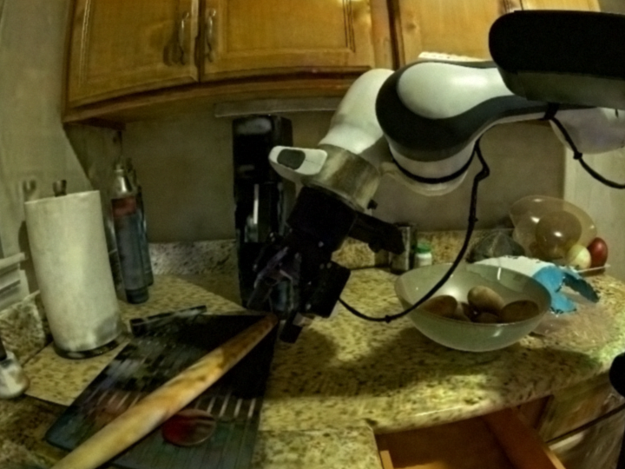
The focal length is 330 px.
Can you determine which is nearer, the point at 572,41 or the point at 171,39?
the point at 572,41

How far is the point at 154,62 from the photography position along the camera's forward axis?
0.569 metres

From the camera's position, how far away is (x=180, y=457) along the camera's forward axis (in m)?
0.290

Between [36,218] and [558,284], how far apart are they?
41.55 inches

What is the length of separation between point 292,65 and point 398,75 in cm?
38.9

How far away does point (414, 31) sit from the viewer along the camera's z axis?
0.569 meters

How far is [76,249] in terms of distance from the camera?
46.4cm

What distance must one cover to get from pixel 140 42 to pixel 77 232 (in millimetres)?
425

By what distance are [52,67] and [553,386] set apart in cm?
117.2

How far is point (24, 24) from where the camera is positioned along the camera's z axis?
0.394m

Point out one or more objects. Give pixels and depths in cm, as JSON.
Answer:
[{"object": "brush", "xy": [3, 362], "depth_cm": 32.8}, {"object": "rolling pin", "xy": [166, 400], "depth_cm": 33.8}, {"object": "paper towel roll", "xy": [84, 290], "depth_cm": 47.9}]

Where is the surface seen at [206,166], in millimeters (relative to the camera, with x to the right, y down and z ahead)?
(-317, -205, 932)

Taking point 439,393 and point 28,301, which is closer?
point 439,393

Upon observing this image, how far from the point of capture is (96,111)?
59.1 cm

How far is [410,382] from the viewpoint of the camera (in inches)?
17.46

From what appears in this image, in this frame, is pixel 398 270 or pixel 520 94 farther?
pixel 398 270

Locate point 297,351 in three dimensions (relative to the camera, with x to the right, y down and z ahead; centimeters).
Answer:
(-2.6, 20.4, 54.9)

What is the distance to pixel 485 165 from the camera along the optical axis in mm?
321
